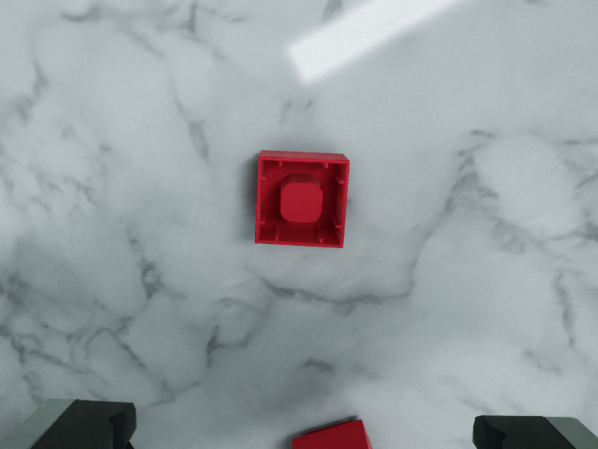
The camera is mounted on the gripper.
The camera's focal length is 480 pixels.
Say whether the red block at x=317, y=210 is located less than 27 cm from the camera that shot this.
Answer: Yes
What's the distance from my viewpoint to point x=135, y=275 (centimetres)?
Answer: 20.0 cm
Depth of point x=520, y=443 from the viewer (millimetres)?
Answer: 74 mm
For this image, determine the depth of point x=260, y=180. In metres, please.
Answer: 0.167 m
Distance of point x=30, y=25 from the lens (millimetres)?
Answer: 171 mm
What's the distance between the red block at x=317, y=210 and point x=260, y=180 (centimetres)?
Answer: 2.3 cm
